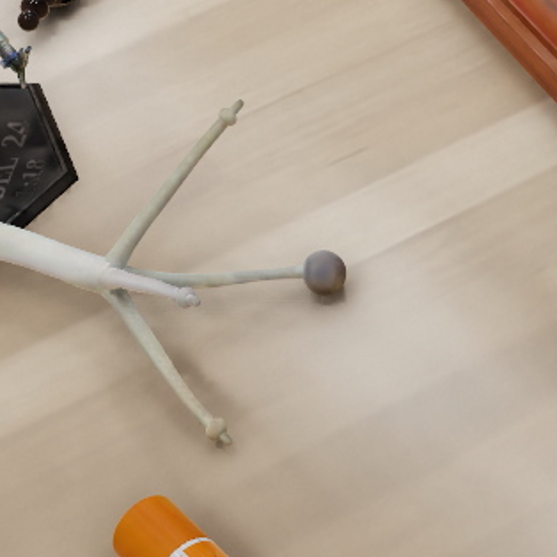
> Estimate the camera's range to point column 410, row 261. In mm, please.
635 mm
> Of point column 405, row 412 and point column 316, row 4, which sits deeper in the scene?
point column 316, row 4
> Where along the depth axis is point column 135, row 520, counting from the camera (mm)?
562 mm
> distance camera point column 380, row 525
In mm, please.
574 mm
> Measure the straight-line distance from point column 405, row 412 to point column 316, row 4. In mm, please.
179 mm
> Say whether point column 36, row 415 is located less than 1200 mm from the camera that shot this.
yes
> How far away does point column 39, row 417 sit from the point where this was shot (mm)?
616 mm
